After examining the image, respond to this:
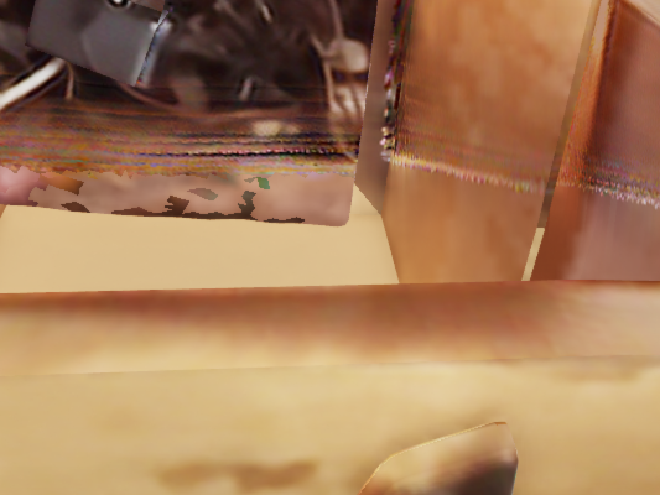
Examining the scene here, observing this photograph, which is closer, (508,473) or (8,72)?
(508,473)

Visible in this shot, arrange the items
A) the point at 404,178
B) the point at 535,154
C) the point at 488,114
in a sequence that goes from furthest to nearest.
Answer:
the point at 404,178
the point at 488,114
the point at 535,154

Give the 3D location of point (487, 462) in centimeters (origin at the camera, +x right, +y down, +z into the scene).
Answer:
(1.9, 2.6, 10.3)

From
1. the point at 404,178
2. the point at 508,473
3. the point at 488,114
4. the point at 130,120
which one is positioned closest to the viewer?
the point at 508,473

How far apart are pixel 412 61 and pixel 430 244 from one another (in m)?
0.11

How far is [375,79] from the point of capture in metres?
0.50

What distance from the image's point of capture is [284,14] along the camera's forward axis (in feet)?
1.14

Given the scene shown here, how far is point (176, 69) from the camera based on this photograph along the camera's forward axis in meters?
0.35

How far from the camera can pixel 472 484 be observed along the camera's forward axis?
10.5 cm

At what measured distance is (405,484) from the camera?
105mm

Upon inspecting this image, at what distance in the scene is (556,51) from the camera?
0.892ft

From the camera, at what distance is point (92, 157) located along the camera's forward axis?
0.39 m

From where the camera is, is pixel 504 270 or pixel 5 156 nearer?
pixel 504 270

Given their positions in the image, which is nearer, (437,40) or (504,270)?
(504,270)

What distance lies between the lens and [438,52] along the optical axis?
16.49 inches

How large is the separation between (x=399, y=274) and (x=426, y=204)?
63 mm

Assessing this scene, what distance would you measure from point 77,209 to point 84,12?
0.10 metres

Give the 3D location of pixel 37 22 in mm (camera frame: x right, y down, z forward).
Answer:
(-111, -85, 333)

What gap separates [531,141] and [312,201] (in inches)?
5.57

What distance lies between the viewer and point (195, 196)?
40.1 cm

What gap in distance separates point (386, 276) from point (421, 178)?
0.223 feet

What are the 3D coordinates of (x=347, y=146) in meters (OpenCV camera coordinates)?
(0.008, -0.045, 0.385)

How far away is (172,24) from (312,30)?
0.06m
